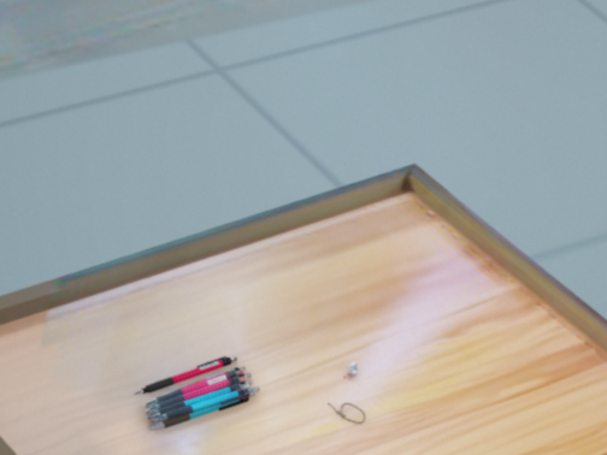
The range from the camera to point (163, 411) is 352 cm.
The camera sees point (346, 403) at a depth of 356 cm.
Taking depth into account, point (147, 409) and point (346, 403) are 24 cm apart.
